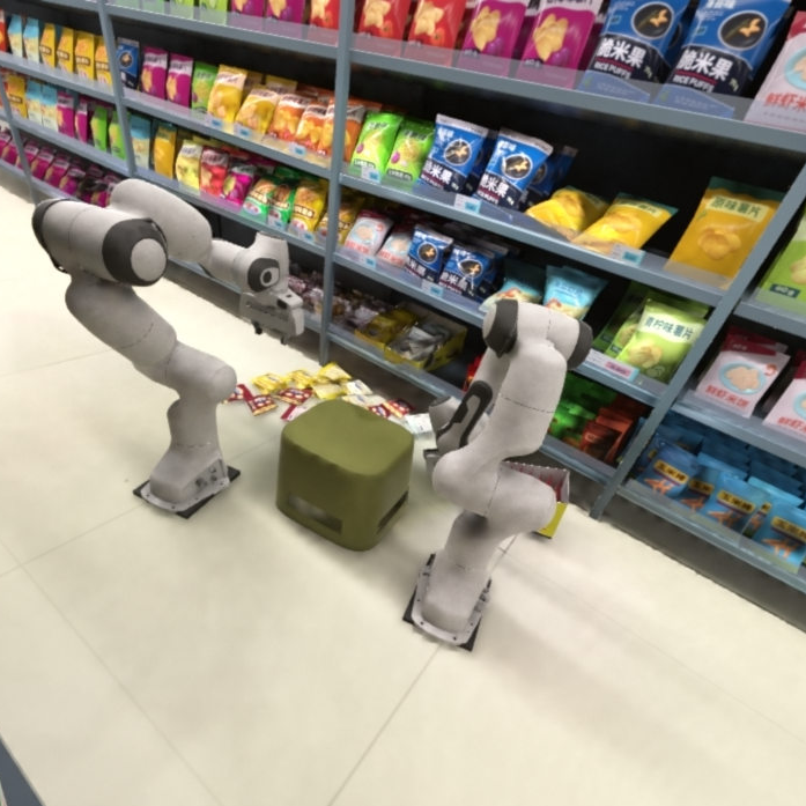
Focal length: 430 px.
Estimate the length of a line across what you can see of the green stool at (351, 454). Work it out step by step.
Actual size ≈ 35.7 cm
Edge pixels: (313, 531), (373, 411)
Apparent size = sqrt((373 - 313)^2 + (531 - 411)^2) = 134 px
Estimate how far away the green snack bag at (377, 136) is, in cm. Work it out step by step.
Actual size ≈ 17.3 cm
Edge pixels: (368, 166), (386, 113)
Apparent size = sqrt((386 - 368)^2 + (166 - 113)^2) = 56 px
Depth = focal length * actual size / apparent size = 430 * 17.3 / 56 = 132.8 cm
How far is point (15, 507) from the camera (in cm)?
102.7
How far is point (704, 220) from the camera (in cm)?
100.4
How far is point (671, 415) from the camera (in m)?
1.398
